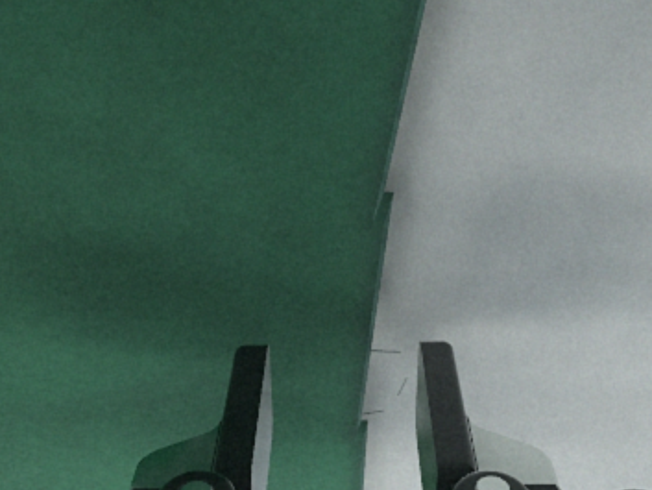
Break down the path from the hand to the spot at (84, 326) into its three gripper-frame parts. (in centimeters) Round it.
left by 5 centimetres, up by 1 centimetre, forward by 1 centimetre
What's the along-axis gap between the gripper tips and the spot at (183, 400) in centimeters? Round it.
2 centimetres
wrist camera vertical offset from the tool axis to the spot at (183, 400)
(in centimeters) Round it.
down by 2 centimetres
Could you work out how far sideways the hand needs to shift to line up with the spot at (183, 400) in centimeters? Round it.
left by 4 centimetres
